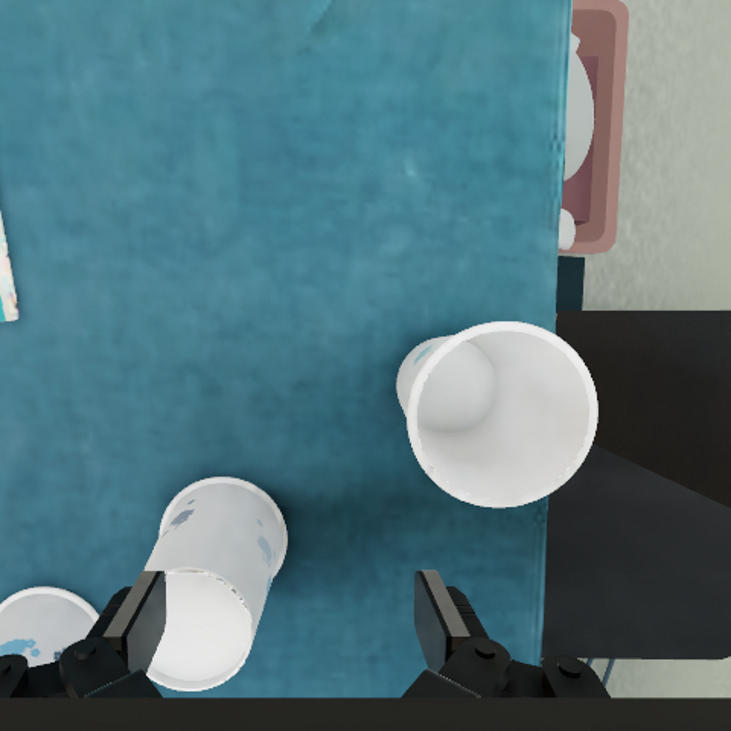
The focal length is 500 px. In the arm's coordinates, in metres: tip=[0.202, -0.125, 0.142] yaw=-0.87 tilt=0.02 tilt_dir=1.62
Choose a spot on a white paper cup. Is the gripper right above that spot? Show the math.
White paper cup: at (541, 402)
Where the gripper would land: (298, 482)
Offset right in the image ~ 0.112 m
Offset up in the image ~ 0.055 m
Image right, in the arm's axes = (cos(yaw), sin(yaw)) = (cos(-0.87), sin(-0.87)) = (0.645, -0.764)
Image up, in the arm's axes = (-sin(yaw), cos(yaw)) = (0.764, 0.645)
Move = offset right * image right + offset up * image up = 0.112 * (0.645, -0.764) + 0.055 * (0.764, 0.645) = (0.114, -0.050) m
Target = tip + move = (0.202, -0.125) + (0.114, -0.050) = (0.316, -0.175) m
Length of the move = sqrt(0.114**2 + (-0.050)**2) = 0.124 m
Lined up (within 0.02 m)? 0.124 >= 0.02, so no
